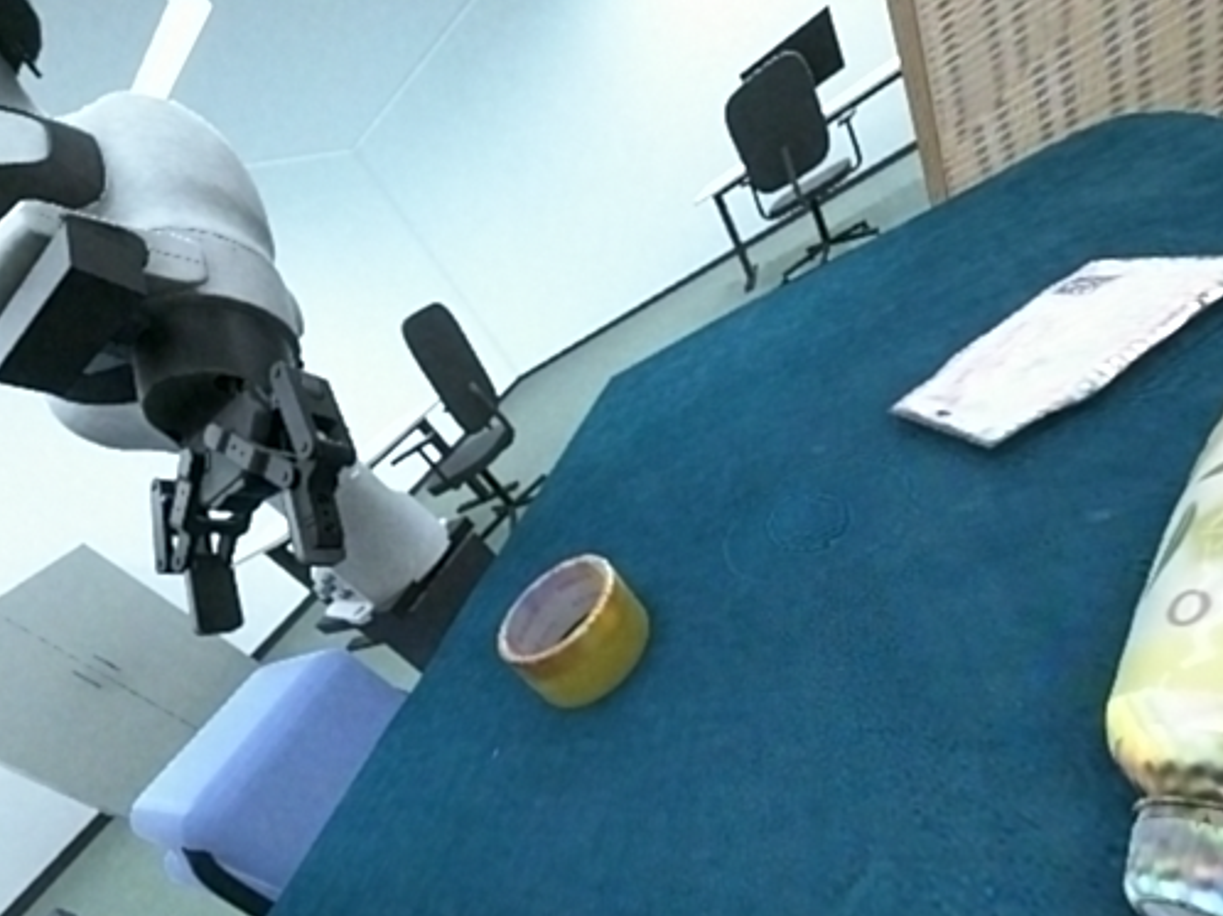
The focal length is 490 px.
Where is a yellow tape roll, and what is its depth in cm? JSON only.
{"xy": [521, 632], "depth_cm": 34.5}
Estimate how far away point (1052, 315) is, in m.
0.313
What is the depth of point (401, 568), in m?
0.602
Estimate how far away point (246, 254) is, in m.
0.293
